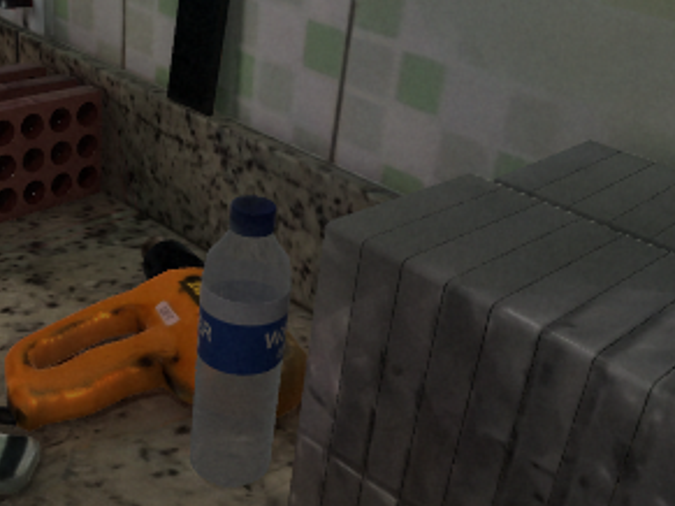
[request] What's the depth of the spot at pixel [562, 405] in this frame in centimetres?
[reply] 39.0
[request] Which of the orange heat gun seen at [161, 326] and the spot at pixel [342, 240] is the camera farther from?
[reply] orange heat gun seen at [161, 326]
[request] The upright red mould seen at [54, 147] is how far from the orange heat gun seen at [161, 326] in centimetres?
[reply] 38.2
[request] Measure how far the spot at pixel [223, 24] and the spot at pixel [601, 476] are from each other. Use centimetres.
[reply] 65.3
